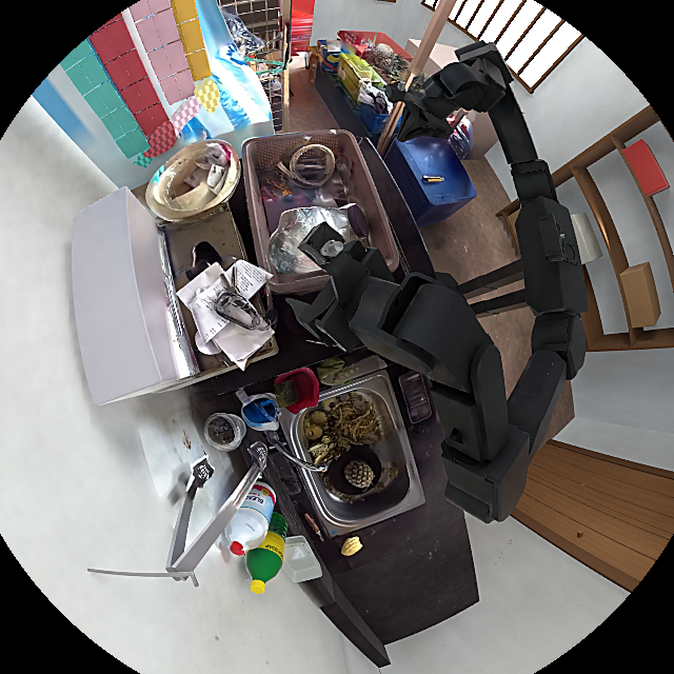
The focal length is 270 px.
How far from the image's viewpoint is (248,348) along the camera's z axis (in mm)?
390

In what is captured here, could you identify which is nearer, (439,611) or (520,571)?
(439,611)

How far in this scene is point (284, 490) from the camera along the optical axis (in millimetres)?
751

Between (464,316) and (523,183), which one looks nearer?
(464,316)

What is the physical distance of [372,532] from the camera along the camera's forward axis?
787 millimetres

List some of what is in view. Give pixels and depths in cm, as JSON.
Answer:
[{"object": "beige bowl", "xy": [184, 179], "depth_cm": 42.7}, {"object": "large white box", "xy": [131, 335], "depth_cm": 23.9}, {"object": "stainless steel sink", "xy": [350, 511], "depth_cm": 84.6}]

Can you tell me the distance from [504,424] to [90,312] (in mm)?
515

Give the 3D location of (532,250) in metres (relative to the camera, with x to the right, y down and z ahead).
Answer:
(0.447, -0.199, 0.479)

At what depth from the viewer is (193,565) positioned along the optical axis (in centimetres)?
14.7

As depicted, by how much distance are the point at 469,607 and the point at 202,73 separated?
2.272m

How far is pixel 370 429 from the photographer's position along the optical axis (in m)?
0.951

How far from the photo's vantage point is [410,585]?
0.786 meters

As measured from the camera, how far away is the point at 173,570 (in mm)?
130

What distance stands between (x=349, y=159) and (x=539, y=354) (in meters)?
0.567

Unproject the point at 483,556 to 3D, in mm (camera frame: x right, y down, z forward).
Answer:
(954, 1426, 1145)

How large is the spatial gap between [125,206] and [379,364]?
742 millimetres

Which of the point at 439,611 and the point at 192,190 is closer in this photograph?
the point at 192,190

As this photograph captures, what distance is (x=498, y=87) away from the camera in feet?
0.812
